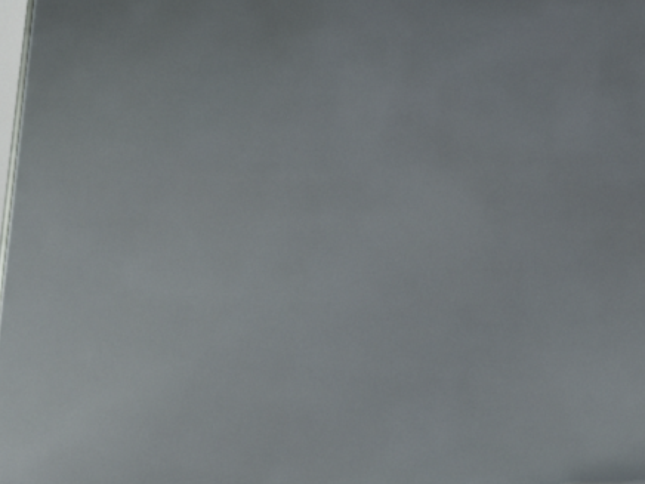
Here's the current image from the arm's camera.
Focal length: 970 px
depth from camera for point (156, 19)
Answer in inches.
4.1
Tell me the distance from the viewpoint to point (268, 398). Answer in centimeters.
9.2
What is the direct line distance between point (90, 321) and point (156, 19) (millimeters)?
34
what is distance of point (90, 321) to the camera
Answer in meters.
0.095
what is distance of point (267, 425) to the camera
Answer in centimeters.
9.1
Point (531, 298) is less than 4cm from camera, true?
No
